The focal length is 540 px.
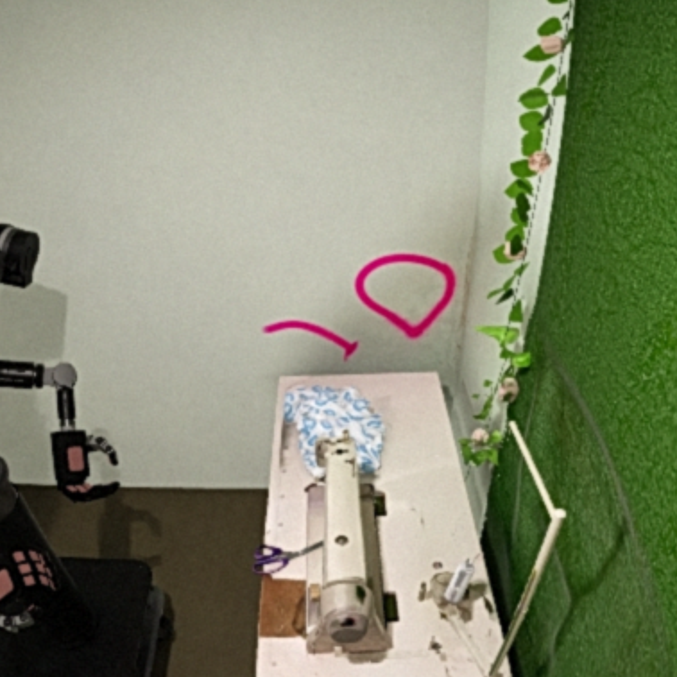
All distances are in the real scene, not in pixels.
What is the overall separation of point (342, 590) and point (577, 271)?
0.753 m

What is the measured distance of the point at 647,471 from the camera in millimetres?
660

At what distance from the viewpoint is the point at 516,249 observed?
3.751ft

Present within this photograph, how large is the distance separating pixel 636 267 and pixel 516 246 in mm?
416

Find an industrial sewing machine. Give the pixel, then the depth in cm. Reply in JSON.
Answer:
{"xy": [357, 584], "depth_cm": 96.1}

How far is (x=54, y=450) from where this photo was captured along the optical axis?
1.307 meters

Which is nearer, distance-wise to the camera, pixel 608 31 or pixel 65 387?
pixel 608 31

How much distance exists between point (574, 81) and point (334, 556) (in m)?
1.061

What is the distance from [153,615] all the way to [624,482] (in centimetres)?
154.6

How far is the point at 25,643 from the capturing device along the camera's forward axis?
4.307 feet

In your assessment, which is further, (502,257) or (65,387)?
(65,387)

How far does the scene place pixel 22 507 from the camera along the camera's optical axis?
1.133 m

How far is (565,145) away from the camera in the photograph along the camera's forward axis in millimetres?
1005

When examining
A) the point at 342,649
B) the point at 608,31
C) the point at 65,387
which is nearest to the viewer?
the point at 608,31

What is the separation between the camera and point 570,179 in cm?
98.7

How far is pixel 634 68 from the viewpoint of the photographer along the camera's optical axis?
70.3 cm

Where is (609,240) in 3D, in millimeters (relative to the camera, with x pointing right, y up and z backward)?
(449, 175, -826)

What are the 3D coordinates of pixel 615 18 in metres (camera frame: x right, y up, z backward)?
(0.455, 0.560, -0.736)
